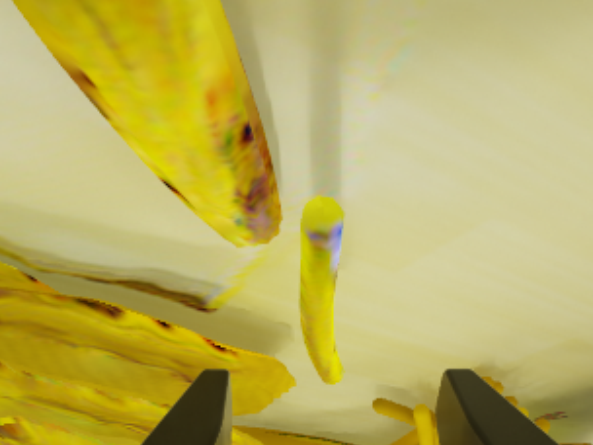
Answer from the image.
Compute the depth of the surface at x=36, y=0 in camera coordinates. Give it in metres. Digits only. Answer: 0.108
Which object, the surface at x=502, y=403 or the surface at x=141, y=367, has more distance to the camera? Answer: surface at x=141, y=367
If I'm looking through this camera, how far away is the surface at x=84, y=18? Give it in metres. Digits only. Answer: 0.110
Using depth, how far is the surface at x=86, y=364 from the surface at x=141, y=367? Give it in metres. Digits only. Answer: 0.016
